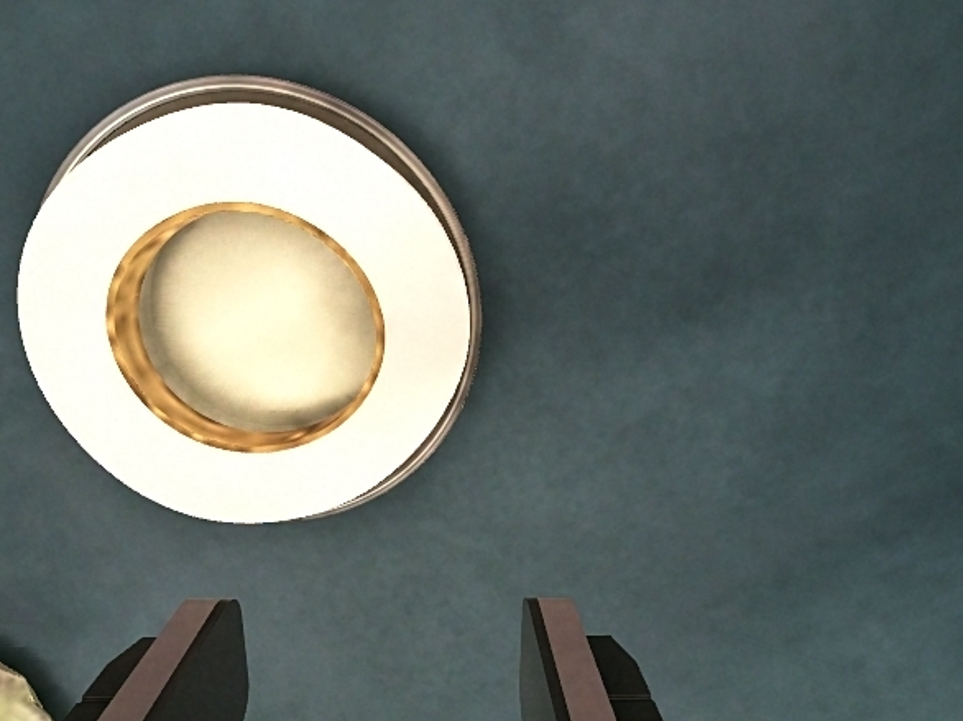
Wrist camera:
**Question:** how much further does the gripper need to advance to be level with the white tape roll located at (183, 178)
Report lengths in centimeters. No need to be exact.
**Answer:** 9cm

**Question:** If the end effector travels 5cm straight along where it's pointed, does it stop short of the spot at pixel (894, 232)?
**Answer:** yes

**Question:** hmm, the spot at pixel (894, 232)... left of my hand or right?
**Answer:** right

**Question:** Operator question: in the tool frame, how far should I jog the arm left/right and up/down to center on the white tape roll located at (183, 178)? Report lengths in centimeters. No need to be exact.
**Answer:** left by 6cm; up by 8cm

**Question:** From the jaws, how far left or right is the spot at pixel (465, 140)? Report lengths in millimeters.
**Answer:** right by 16mm

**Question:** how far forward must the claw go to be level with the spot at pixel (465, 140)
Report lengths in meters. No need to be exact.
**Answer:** 0.11m

